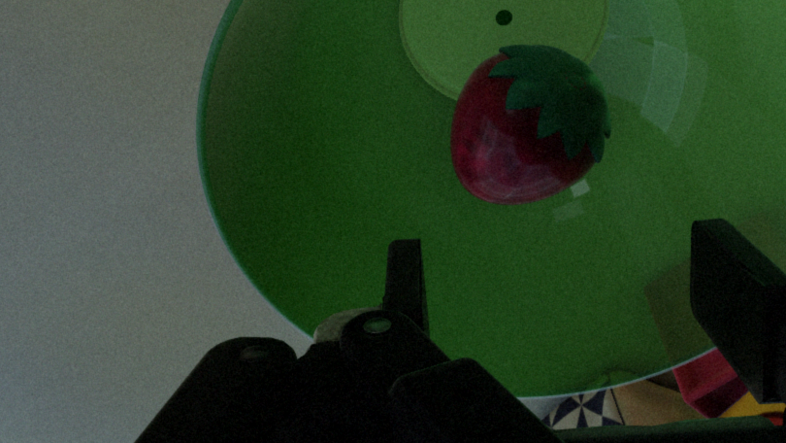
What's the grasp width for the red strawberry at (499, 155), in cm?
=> 4.6
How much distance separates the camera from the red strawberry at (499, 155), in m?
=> 0.223
